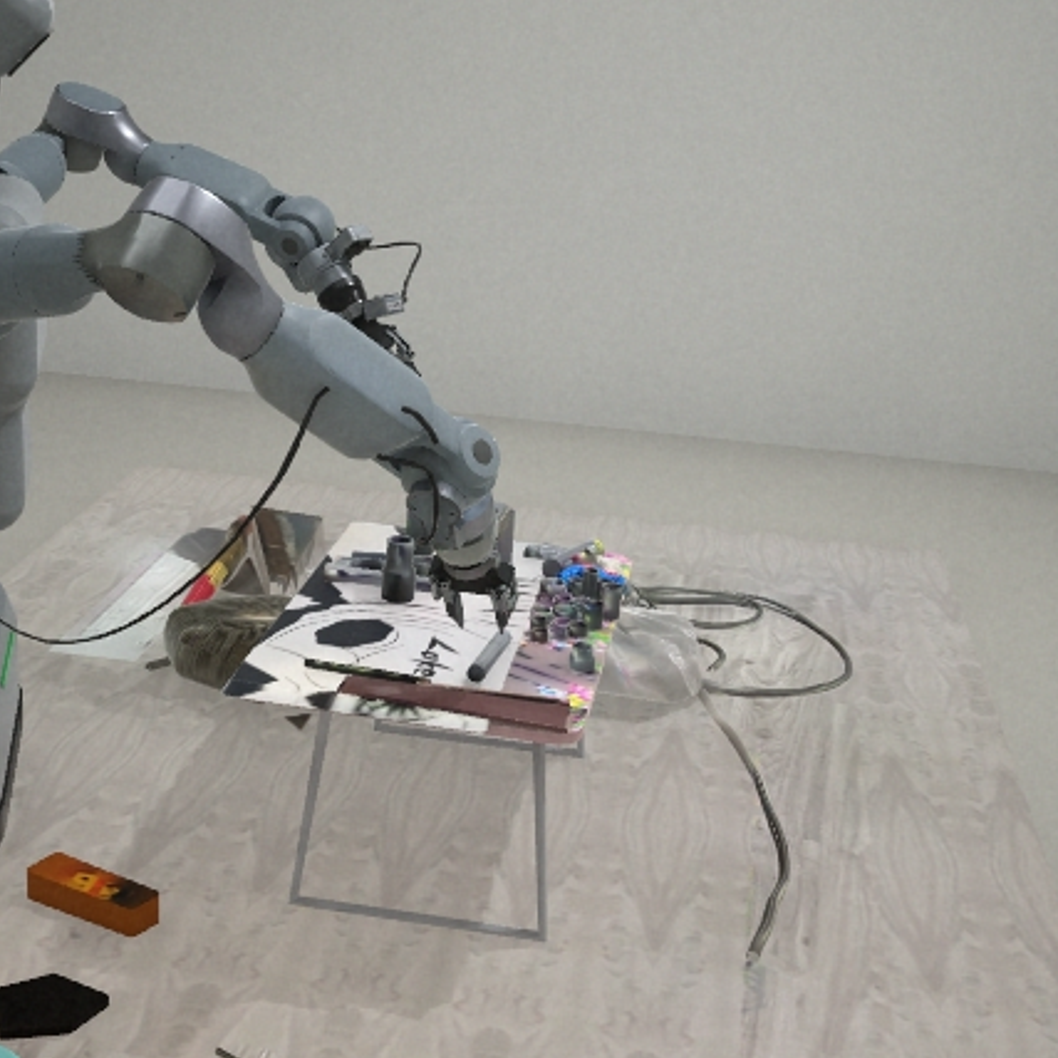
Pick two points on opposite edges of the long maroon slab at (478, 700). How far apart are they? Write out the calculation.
True size ≈ 25.7 cm
Endpoints: (343, 678), (569, 716)
Apparent size = √((569 − 343)² + (716 − 678)²) = 229 px
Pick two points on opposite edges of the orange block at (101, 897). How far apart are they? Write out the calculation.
True size ≈ 17.0 cm
Endpoints: (27, 869), (158, 920)
Apparent size = √((158 − 27)² + (920 − 869)²) = 141 px
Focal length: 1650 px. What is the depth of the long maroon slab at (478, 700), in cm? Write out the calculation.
Depth = focal length × true size / apparent size = 1650 × 25.7 / 229 = 185.2 cm
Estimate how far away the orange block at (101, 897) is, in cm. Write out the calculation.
Depth = focal length × true size / apparent size = 1650 × 17.0 / 141 = 198.9 cm
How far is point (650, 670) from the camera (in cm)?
248.0
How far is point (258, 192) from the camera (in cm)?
234.4
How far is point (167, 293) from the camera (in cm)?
141.9
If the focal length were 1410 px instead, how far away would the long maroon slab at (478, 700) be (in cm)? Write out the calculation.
Depth = focal length × true size / apparent size = 1410 × 25.7 / 229 = 158.2 cm
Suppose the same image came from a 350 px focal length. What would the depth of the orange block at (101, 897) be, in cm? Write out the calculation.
Depth = focal length × true size / apparent size = 350 × 17.0 / 141 = 42.2 cm
